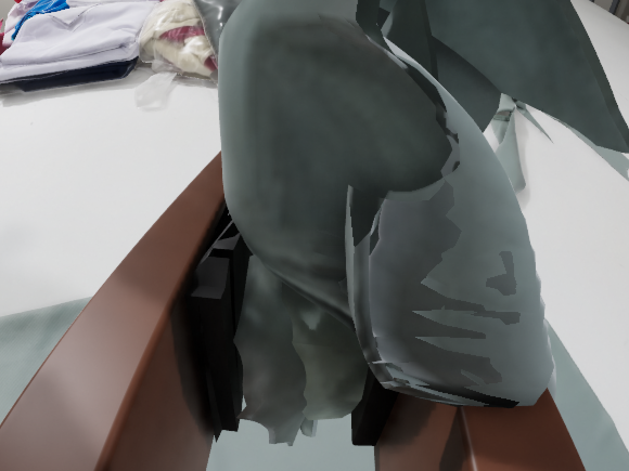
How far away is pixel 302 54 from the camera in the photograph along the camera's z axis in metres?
0.02

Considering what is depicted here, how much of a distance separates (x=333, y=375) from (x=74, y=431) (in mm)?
29

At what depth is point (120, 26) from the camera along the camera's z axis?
452 mm

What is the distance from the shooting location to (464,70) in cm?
6.6

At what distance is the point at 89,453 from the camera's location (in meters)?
0.02

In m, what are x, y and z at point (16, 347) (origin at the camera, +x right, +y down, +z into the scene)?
(-0.225, 0.088, 0.228)

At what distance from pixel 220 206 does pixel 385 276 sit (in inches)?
1.11

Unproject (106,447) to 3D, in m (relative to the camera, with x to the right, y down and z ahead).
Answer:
(-0.012, 0.012, 0.018)

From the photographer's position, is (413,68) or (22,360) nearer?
(413,68)

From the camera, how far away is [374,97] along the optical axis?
2.1 cm

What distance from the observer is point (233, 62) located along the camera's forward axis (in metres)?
0.02

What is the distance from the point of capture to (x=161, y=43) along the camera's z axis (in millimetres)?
437

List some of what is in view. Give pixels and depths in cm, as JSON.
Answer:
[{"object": "bagged cream garment", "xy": [162, 38], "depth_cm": 43.5}, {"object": "folded navy cloth", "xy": [117, 72], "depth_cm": 45.0}, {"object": "grey fabric strip", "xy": [405, 277], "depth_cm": 1.9}]

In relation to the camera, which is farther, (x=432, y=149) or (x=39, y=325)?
(x=39, y=325)

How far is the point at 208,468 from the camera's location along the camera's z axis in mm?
201

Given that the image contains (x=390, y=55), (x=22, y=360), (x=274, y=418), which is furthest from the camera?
(x=22, y=360)

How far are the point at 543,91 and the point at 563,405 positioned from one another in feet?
0.94

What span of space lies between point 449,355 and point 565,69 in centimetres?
3.3
